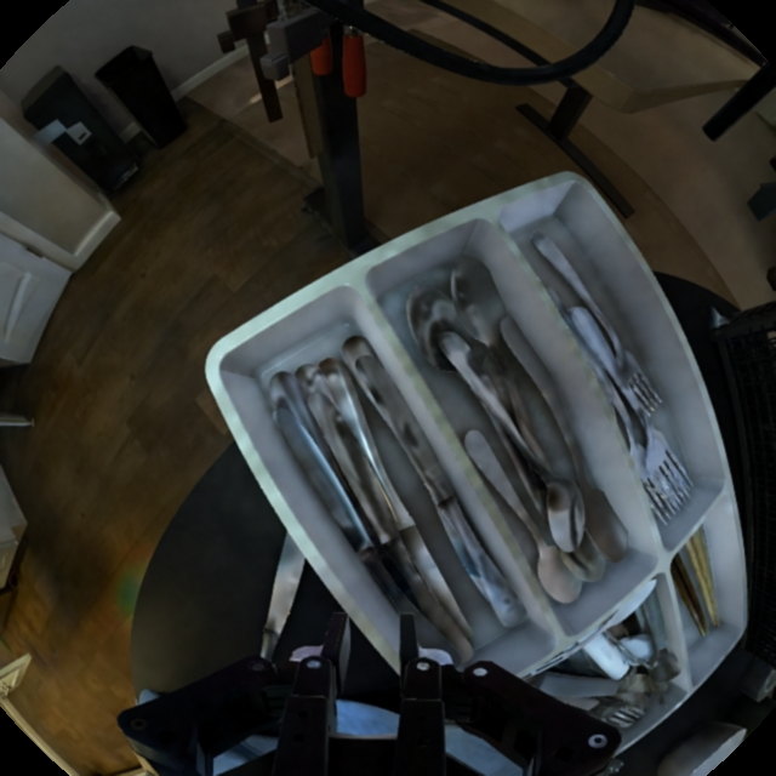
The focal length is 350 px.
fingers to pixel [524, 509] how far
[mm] 124
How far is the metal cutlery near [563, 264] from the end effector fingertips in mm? 262
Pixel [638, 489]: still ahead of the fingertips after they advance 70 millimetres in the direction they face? no
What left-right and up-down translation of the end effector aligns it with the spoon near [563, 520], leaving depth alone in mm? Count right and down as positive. 116, -34
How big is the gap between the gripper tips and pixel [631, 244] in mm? 284
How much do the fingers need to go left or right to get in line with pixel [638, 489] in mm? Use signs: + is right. 166
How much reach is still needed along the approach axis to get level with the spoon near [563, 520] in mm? 51
